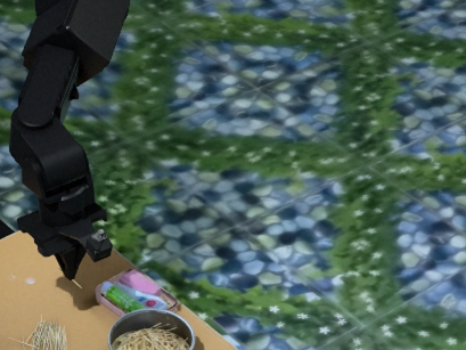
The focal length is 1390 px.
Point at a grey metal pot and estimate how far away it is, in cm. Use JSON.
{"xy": [155, 317], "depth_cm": 190.6}
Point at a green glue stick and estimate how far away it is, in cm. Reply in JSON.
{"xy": [124, 302], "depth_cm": 193.0}
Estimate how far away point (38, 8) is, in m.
1.952
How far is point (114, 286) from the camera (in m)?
1.951
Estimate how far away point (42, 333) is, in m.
1.908
